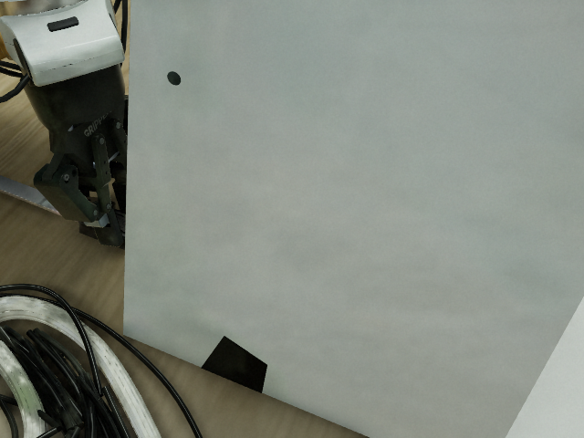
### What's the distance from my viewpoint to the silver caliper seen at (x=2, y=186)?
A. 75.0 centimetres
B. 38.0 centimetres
A. 75.0 centimetres

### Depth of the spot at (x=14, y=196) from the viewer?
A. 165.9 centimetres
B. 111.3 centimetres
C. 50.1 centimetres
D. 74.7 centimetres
D. 74.7 centimetres

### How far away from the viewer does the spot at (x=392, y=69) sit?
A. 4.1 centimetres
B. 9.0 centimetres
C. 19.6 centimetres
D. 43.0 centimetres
D. 43.0 centimetres

